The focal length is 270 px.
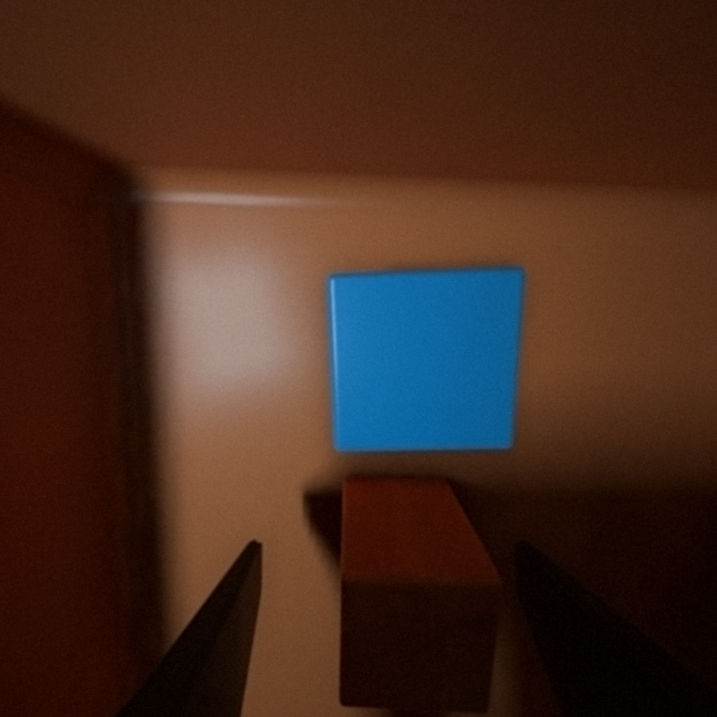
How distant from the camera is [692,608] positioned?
0.095 m

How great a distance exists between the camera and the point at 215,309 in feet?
0.226

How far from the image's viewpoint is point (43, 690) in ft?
0.209

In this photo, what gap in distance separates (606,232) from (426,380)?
0.069m

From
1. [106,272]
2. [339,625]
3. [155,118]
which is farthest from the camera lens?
[339,625]

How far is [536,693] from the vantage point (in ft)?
0.330

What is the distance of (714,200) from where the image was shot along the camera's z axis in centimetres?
6.9

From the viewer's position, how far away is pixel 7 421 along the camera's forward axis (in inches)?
1.96

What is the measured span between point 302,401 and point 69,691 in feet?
0.312

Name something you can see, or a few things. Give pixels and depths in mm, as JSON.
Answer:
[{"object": "blue cube", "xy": [388, 385], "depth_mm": 44}]

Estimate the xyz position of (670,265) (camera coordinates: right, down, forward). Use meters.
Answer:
(0.079, -0.025, 0.074)

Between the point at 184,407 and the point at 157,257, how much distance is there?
42 mm

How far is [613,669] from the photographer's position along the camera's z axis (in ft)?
0.151

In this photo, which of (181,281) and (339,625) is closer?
(181,281)

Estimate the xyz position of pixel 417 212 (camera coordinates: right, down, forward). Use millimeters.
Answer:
(14, -38, 67)

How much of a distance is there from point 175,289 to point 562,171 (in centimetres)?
9.6

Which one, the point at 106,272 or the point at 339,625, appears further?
the point at 339,625

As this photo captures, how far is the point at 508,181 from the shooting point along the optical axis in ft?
0.204
